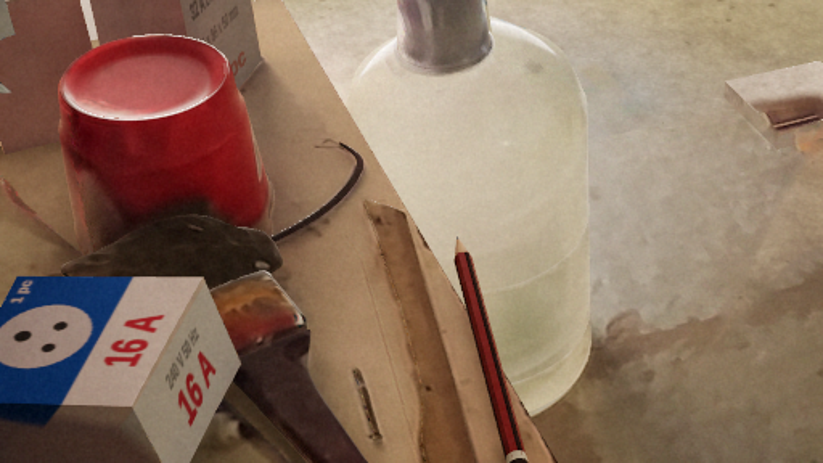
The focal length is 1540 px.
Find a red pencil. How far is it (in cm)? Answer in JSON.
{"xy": [468, 277], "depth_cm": 66.2}
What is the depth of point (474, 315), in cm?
64.2
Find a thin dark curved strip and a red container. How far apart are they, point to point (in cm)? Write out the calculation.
Thin dark curved strip: at (314, 216), depth ~ 71.0 cm
Red container: at (163, 135), depth ~ 65.0 cm
Difference in the image plane ~ 6.9 cm
Depth difference = 71.0 - 65.0 = 6.0 cm
Straight-line distance = sqrt(difference in the image plane**2 + depth difference**2) = sqrt(6.9**2 + 6.0**2) = 9.1 cm
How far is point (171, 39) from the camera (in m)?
0.709
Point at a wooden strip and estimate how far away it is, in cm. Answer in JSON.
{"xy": [384, 219], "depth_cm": 70.5}
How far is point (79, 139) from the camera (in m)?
0.658
